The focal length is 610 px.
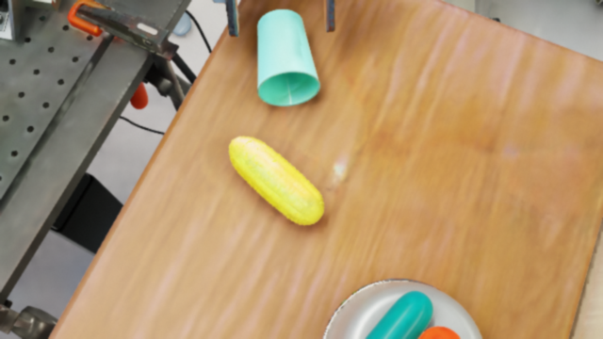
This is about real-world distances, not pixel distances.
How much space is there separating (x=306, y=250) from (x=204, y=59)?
3.265ft

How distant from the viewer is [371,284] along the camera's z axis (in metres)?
0.458

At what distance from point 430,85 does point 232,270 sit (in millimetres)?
226

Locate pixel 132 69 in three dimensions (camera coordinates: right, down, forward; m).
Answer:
(-0.158, -0.094, 0.572)

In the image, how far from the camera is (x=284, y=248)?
1.540ft

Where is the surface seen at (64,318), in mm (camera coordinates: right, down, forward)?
(-173, 109, 449)

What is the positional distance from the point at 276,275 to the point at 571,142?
0.870 feet

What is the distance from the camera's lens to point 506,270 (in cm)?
46.7

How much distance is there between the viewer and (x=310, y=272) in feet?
1.520

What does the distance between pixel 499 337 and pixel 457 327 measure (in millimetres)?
67

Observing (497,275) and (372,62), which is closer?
(497,275)

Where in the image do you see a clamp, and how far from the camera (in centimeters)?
(89,22), 56.3 centimeters

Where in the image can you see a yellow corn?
(277,173)

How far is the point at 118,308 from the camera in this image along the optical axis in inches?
17.78

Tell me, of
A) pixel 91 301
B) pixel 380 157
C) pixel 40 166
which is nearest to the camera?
pixel 91 301

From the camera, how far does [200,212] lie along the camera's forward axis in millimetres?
478

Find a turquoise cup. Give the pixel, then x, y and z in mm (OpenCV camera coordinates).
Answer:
(284, 70), at (-13, -76, 466)

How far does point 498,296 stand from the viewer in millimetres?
460

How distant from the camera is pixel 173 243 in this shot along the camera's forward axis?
46.9 cm

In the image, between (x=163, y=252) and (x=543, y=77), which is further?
(x=543, y=77)
